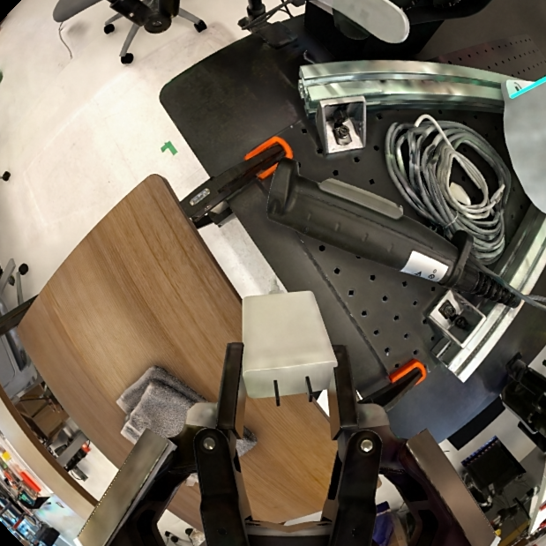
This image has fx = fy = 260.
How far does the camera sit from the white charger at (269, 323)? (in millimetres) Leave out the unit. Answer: 114
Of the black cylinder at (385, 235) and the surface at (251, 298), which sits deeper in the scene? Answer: black cylinder at (385, 235)
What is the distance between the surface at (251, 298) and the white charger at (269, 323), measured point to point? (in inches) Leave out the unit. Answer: 0.8
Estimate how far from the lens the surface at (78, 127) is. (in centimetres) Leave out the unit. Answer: 95.2
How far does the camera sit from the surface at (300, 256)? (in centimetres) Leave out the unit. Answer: 24.9
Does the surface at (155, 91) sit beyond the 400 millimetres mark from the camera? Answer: Yep
